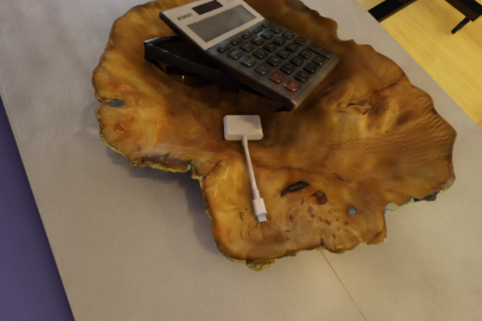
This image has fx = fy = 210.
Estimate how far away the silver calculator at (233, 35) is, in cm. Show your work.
Real size ≈ 14.0 cm
Edge pixels: (182, 5), (317, 85)
Size in the image = sqrt((317 - 182)^2 + (85 - 5)^2) = 157 px
Distance from the camera = focal length * real size / size in the image = 210 * 14.0 / 157 = 18.7 cm
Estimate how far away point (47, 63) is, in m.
0.253
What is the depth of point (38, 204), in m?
0.210
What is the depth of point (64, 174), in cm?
21.7
